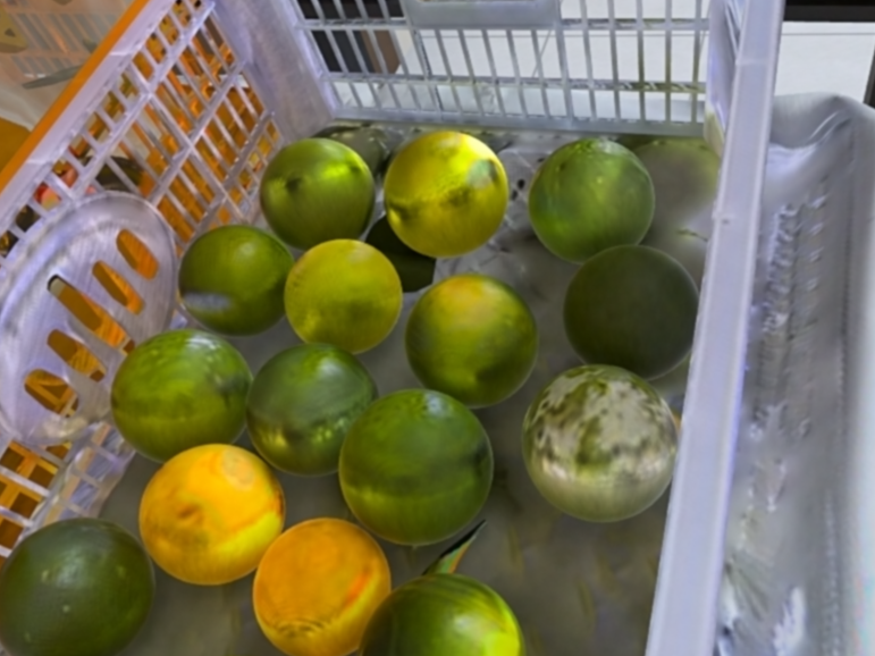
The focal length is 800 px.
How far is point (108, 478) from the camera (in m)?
0.382
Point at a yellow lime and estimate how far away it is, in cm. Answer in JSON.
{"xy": [428, 208], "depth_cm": 37.5}
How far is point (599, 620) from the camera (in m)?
0.301
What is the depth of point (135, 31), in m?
0.380
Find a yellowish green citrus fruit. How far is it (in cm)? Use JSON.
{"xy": [463, 350], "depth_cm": 32.3}
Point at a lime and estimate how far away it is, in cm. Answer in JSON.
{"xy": [410, 498], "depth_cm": 29.2}
